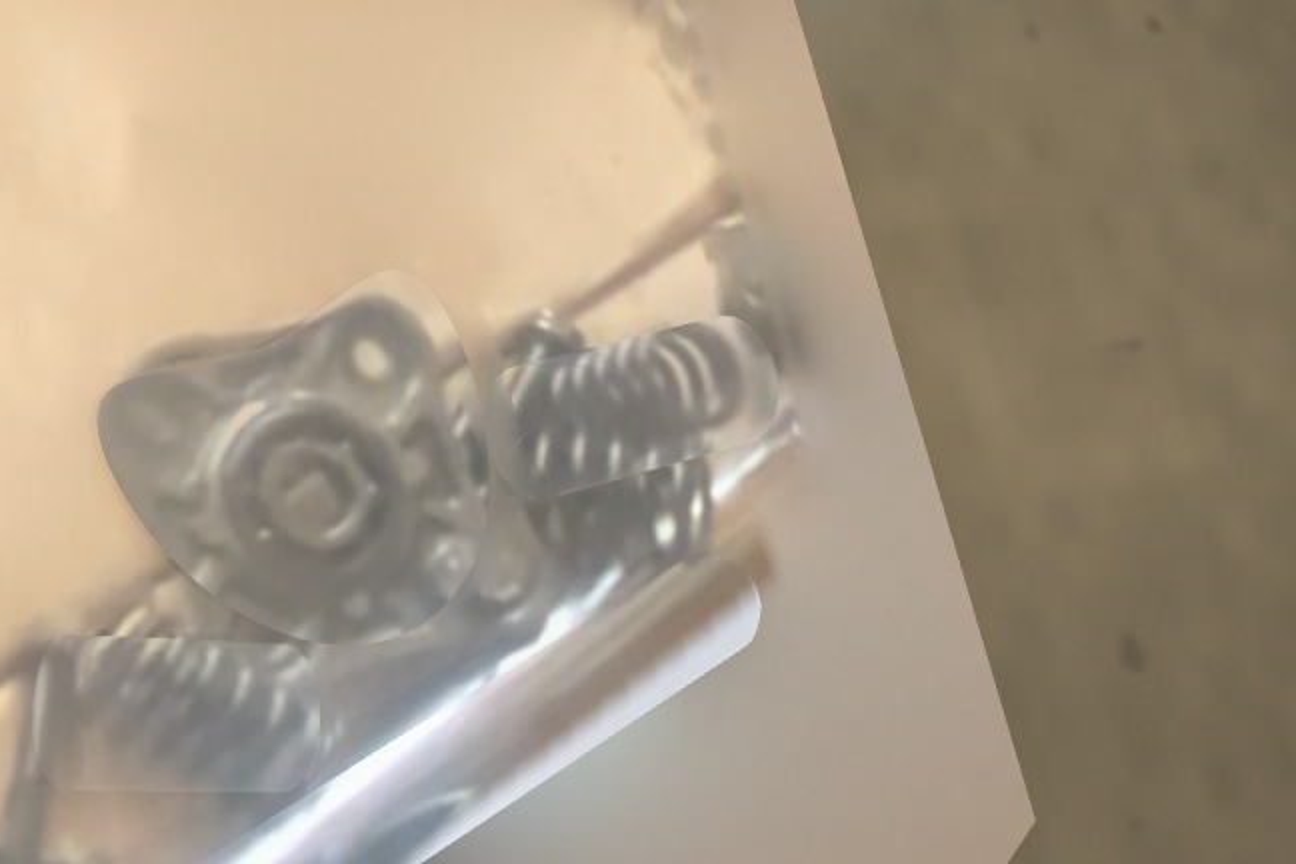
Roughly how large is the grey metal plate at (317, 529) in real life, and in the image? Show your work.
Physical span ≈ 5.4 cm
Edges: (260, 348), (385, 639)
Apparent span = √((385 - 260)² + (639 - 348)²) = 317 px
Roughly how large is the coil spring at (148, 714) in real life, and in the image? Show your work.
Physical span ≈ 4.4 cm
Edges: (32, 710), (319, 720)
Apparent span = √((319 - 32)² + (720 - 710)²) = 287 px
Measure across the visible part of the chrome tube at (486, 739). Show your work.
Physical span ≈ 1.9 cm
Edges: (460, 698), (521, 795)
Apparent span = √((521 - 460)² + (795 - 698)²) = 115 px
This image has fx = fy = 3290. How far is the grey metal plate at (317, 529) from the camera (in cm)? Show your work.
Distance = focal length · physical span / apparent span = 3290 · 5.4 / 317 = 56.0 cm
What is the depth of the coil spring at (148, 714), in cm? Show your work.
Distance = focal length · physical span / apparent span = 3290 · 4.4 / 287 = 50.4 cm
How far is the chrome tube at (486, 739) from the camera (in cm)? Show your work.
Distance = focal length · physical span / apparent span = 3290 · 1.9 / 115 = 54.4 cm
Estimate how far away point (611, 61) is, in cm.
62.9
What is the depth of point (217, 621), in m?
0.538
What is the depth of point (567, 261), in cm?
60.6
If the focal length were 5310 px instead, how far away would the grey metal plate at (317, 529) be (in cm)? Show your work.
Distance = focal length · physical span / apparent span = 5310 · 5.4 / 317 = 90.5 cm
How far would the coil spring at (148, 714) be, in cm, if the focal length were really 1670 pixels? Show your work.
Distance = focal length · physical span / apparent span = 1670 · 4.4 / 287 = 25.6 cm
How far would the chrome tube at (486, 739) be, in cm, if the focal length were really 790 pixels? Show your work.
Distance = focal length · physical span / apparent span = 790 · 1.9 / 115 = 13.1 cm
